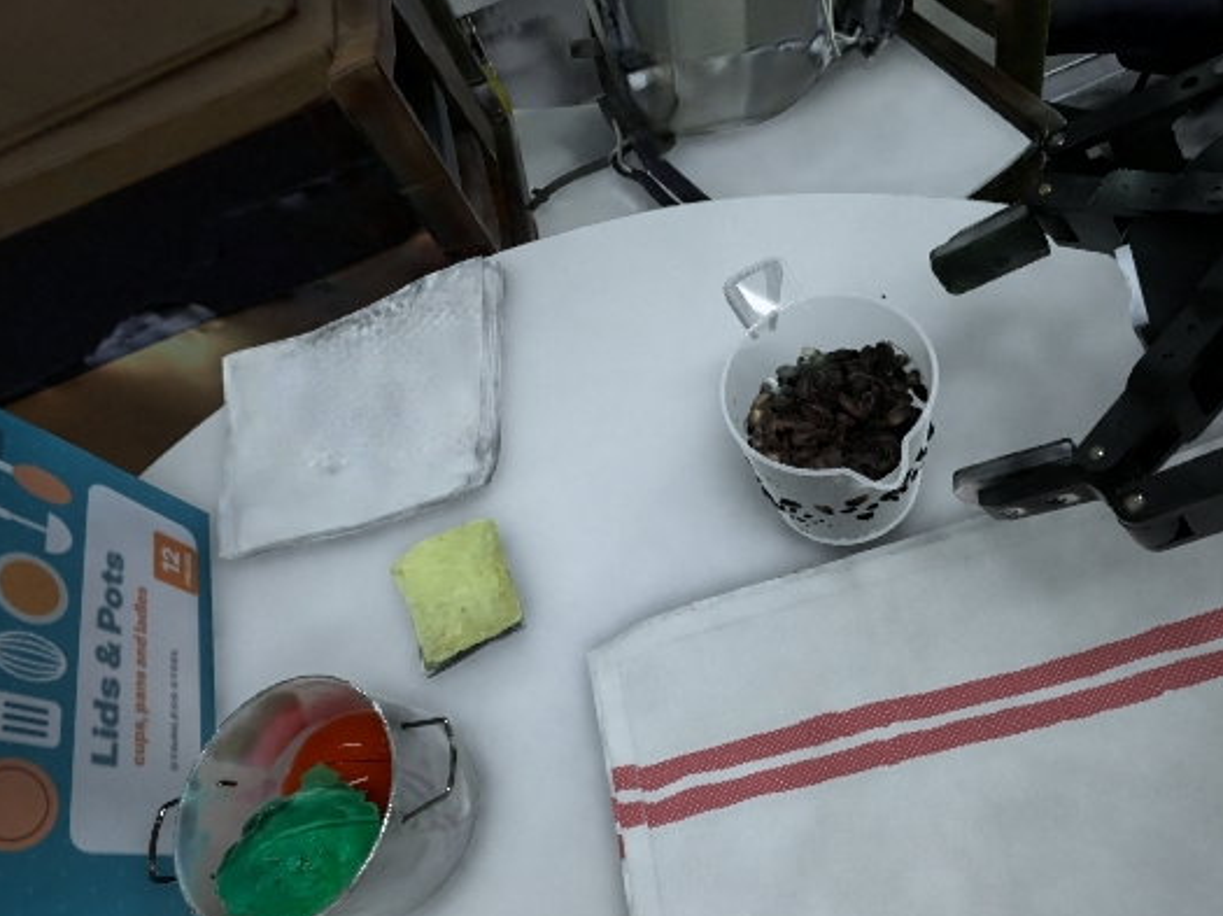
the small white folded cloth @ (315, 427) real width - 173 millimeters
the clear measuring cup @ (825, 329) distance to camera - 318 millimeters
line length the silver metal container @ (250, 767) to the clear measuring cup @ (825, 329) - 306 millimeters
the small white folded cloth @ (315, 427) camera distance - 434 millimeters
